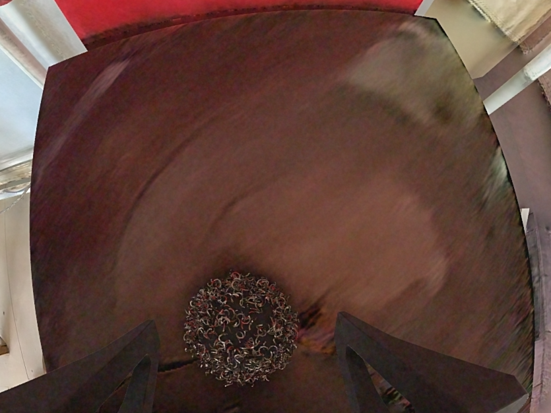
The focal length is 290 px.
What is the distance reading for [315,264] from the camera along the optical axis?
0.16 metres

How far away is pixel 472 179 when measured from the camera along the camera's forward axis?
0.599ft

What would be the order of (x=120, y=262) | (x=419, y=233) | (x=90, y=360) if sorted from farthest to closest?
(x=419, y=233), (x=120, y=262), (x=90, y=360)

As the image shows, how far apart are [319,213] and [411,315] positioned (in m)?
0.08

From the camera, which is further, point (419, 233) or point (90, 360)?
point (419, 233)

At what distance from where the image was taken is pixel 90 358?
62mm

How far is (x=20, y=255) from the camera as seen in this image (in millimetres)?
652

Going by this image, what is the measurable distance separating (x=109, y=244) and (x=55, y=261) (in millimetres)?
42

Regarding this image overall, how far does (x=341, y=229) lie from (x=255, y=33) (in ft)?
0.50

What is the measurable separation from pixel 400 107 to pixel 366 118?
0.03 m

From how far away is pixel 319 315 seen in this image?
0.495ft

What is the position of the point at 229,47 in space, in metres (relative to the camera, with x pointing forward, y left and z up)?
(0.185, 0.031, 0.113)

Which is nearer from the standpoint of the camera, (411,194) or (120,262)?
(120,262)

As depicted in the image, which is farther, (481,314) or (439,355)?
(481,314)

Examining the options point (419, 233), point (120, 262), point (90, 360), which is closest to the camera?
point (90, 360)

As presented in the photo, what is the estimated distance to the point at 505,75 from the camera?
2.360 feet

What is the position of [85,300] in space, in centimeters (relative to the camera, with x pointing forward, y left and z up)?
(14.0, 11.0, -5.5)

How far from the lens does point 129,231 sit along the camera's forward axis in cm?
15.1

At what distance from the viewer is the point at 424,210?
17.1cm

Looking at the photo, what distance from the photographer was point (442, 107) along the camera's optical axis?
0.19 meters

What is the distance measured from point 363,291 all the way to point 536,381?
3.522 feet

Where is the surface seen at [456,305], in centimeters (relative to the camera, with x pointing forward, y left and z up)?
(16.1, -12.0, -6.3)

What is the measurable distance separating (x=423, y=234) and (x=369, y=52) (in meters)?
0.14
